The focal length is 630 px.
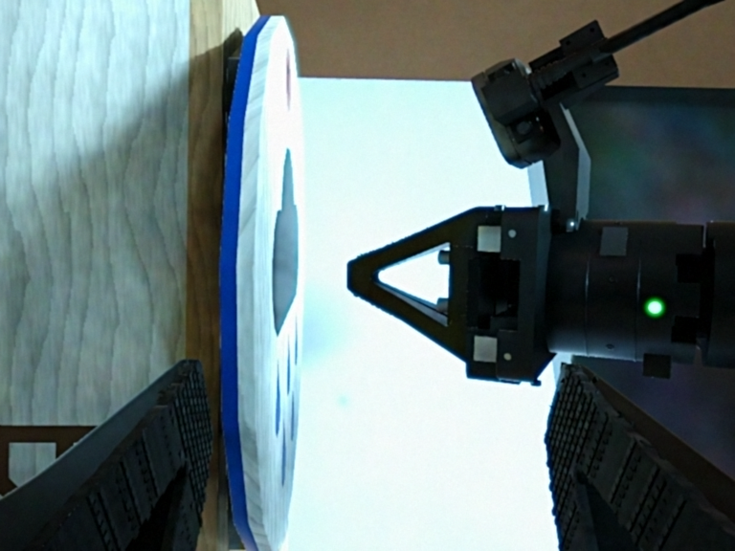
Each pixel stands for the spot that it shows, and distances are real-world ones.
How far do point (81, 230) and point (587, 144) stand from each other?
2.328 feet

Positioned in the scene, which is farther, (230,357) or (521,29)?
(521,29)

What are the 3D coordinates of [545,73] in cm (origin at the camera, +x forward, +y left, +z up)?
(23.5, -6.7, 7.6)

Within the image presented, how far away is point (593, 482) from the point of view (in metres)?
0.080

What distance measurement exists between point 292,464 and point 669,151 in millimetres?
706

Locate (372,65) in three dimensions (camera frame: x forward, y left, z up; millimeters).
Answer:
(680, -6, 226)

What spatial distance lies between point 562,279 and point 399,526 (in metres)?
0.343

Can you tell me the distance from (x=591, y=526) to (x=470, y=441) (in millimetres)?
478

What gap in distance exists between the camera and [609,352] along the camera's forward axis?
249 mm

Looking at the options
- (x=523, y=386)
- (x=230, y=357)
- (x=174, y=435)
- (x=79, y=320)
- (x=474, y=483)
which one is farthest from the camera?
(x=523, y=386)

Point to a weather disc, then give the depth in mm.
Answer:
[258,153], 114 mm

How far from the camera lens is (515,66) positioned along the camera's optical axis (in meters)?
0.262

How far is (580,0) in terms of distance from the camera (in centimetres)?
59.8

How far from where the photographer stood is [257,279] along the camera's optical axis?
0.113 m

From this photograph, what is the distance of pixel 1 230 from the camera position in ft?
0.457

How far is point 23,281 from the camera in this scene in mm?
140

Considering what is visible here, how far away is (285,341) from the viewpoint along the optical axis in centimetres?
17.1

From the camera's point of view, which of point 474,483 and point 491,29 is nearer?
point 474,483
